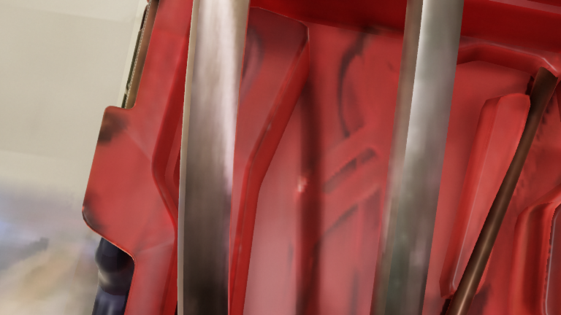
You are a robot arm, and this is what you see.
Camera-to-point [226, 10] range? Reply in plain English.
That's 0.080 meters.

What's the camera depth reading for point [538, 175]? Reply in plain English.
That's 0.223 meters.

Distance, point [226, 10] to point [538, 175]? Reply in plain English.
Straight line: 0.187 meters.

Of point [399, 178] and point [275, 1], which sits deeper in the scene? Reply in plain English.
Point [275, 1] is the farther one.

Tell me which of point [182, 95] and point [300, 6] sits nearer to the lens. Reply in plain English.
Point [182, 95] sits closer.

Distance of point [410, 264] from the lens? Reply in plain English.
Somewhere near 0.096 meters.

